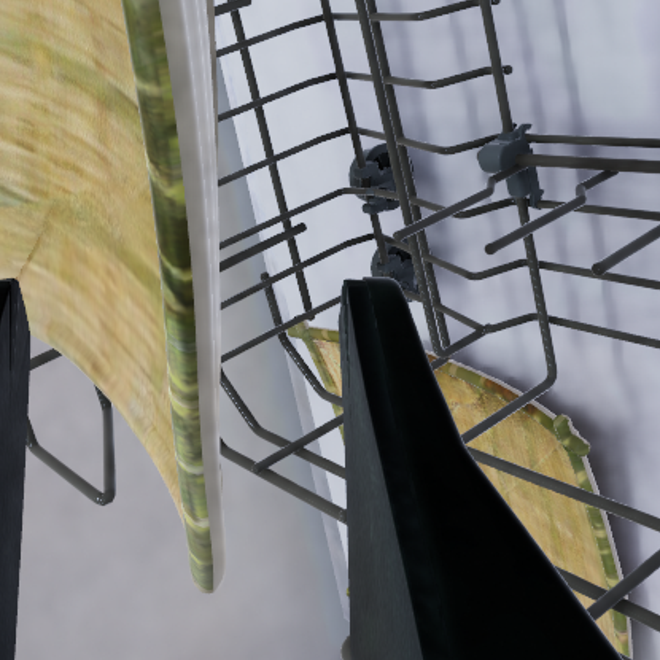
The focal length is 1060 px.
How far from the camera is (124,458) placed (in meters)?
0.725

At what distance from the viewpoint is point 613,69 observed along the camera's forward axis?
0.434m

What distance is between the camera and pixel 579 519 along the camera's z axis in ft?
1.795

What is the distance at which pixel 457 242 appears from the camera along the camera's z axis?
0.558 metres

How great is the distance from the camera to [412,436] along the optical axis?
10.7 centimetres

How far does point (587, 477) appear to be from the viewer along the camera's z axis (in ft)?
1.695

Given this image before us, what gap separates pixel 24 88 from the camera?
25.8 cm

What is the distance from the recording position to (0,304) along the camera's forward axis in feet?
0.383

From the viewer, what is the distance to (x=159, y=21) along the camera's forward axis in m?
0.129
